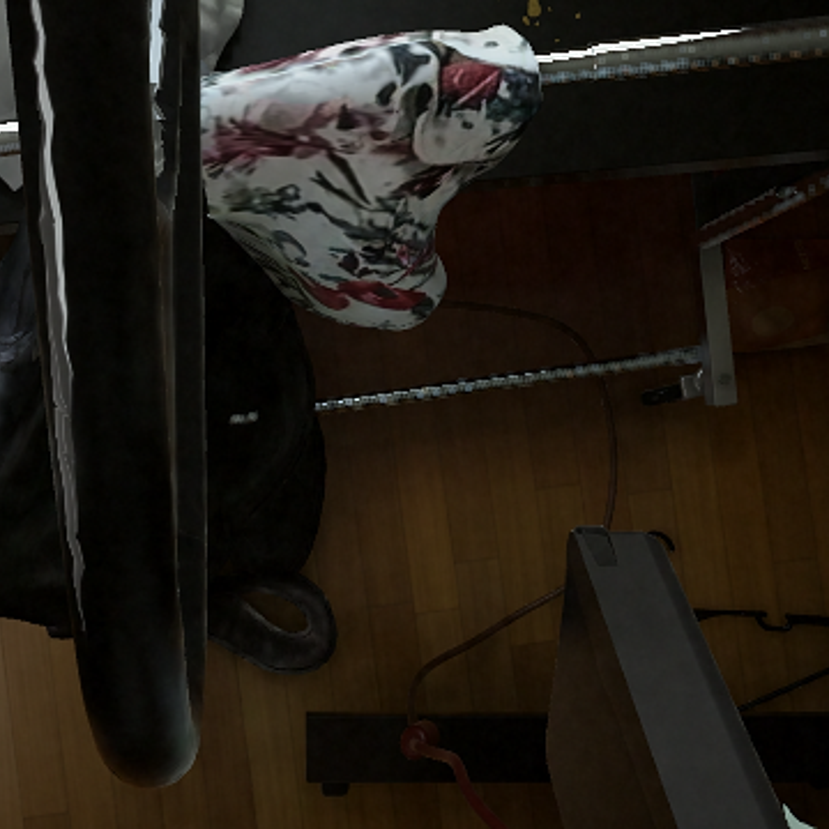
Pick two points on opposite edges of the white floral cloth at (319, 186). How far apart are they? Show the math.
Real size ≈ 15.8 cm
Edges: (207, 195), (485, 174)
Size in the image = sqrt((485 - 207)^2 + (195 - 174)^2) = 279 px
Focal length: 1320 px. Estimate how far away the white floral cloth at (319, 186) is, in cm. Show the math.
Distance = focal length * real size / size in the image = 1320 * 15.8 / 279 = 74.8 cm
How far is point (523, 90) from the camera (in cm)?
65.8
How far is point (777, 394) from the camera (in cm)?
154.0
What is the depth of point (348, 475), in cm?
152.6
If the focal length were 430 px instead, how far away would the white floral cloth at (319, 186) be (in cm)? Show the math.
Distance = focal length * real size / size in the image = 430 * 15.8 / 279 = 24.4 cm
